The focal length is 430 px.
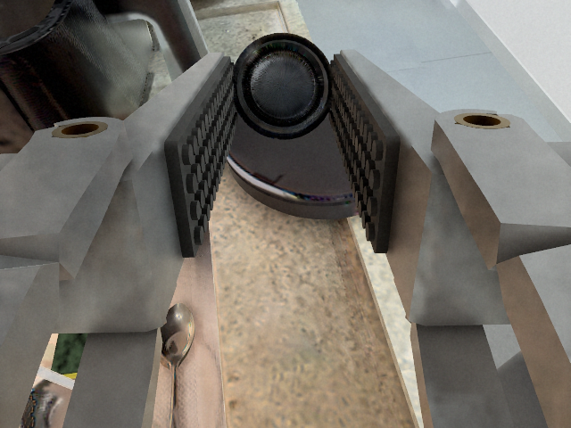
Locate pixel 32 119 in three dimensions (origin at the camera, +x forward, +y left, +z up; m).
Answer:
(0.304, 0.179, 0.067)

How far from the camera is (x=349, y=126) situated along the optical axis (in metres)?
0.089

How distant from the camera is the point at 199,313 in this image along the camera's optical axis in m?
0.465

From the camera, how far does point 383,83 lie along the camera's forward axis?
0.086 meters

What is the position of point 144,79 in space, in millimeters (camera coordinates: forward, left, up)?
(431, 142, 134)

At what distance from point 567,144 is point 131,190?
0.054 metres

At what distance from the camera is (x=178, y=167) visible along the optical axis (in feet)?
0.205

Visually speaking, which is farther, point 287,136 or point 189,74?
point 287,136

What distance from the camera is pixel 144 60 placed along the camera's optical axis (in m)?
0.440

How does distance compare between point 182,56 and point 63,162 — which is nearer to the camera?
point 63,162

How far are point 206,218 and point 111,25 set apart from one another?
34.6 centimetres

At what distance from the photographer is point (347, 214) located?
1.047 ft

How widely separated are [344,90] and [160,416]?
40.4cm

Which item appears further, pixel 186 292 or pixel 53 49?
pixel 186 292

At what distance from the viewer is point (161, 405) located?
41.3 cm

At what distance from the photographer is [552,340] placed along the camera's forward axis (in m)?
0.021

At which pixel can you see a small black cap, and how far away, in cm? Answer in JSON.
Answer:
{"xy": [295, 90], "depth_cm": 13.3}

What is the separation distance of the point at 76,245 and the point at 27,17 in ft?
1.800
